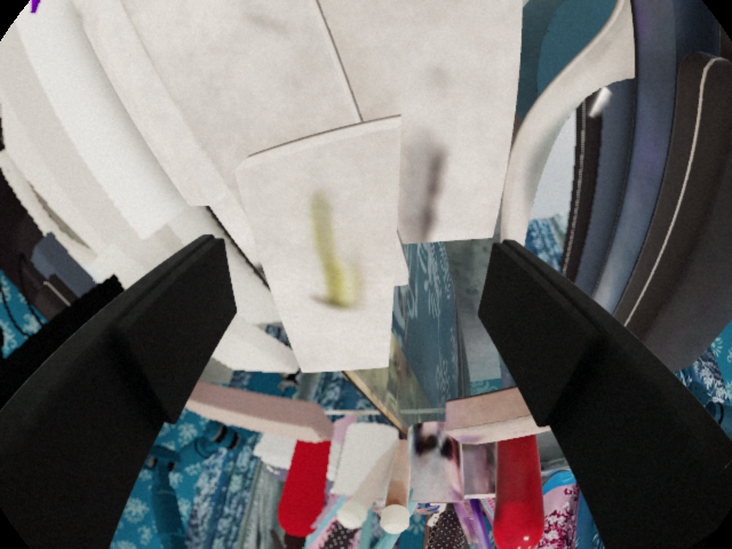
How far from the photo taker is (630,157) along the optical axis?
0.065m

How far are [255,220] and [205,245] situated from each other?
0.79 inches

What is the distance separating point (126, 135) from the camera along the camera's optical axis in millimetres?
71

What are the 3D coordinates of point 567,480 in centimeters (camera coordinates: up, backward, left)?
(-25.3, -24.5, -24.7)

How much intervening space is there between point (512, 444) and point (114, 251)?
1.176ft

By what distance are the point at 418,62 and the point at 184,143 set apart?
0.227 feet

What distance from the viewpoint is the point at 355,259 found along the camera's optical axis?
0.088 meters

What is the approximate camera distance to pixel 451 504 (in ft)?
0.833

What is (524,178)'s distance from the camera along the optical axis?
0.272 ft

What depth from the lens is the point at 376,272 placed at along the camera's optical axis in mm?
91

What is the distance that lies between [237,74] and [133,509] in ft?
0.421

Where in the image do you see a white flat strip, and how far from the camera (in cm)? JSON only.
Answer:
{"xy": [136, 92], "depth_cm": 5.5}

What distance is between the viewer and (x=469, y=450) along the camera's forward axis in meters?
0.299

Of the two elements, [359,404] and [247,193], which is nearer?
[247,193]

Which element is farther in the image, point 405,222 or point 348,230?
point 405,222

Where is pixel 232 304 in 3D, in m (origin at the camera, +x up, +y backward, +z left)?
(-0.008, -0.076, 0.036)

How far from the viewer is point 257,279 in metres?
0.135
